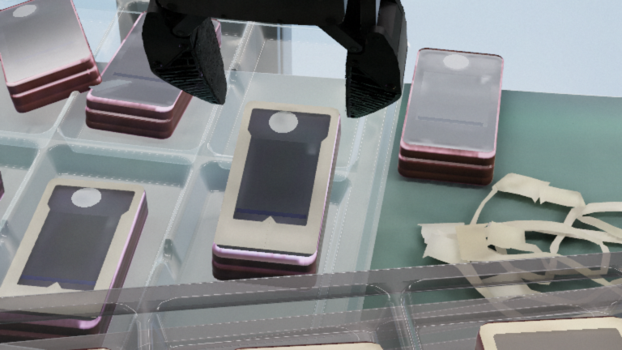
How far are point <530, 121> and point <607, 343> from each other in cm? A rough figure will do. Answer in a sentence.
Measured in 3D, the distance from point <530, 121> to point <607, 343> is 32 cm.
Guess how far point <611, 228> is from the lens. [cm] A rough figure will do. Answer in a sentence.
The range from the camera to point <611, 228> is 63 cm.
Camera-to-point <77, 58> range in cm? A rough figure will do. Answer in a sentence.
Relative to the camera, point <77, 58> sits at a depth of 71 cm.
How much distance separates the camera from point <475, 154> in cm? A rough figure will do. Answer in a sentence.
Point <475, 154> sits 66 cm from the camera.
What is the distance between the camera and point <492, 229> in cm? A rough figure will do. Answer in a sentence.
The picture puts point <492, 229> at a depth of 63 cm.
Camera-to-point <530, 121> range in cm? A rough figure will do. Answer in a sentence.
Point <530, 121> has a depth from the camera of 71 cm.
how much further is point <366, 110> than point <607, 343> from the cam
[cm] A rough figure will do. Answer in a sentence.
The depth of point <366, 110> exceeds that of point <607, 343> by 20 cm.
